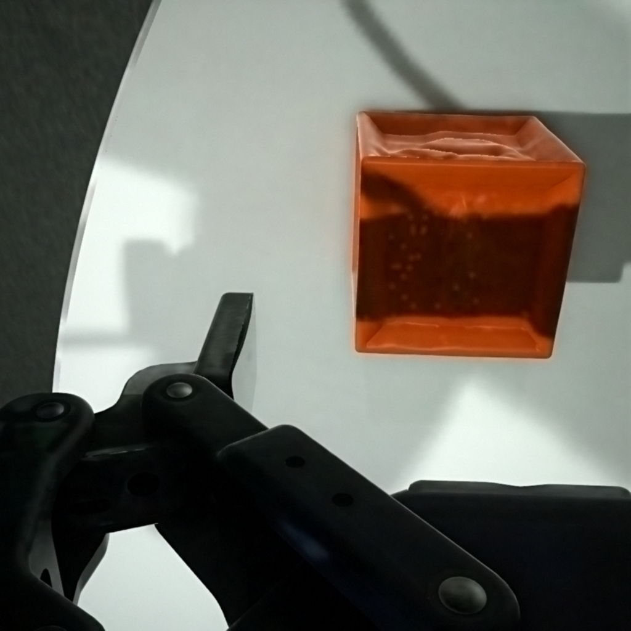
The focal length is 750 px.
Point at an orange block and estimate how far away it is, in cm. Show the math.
Location: (424, 202)
Edge pixels: (353, 231), (573, 238)
Apparent size = √((573 - 353)² + (238 - 231)²) = 220 px
Actual size ≈ 5.4 cm
Depth = focal length · actual size / apparent size = 750 · 5.4 / 220 = 18.4 cm
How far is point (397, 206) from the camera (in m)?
0.19
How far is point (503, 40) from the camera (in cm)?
21.6
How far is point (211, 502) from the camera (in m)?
0.12
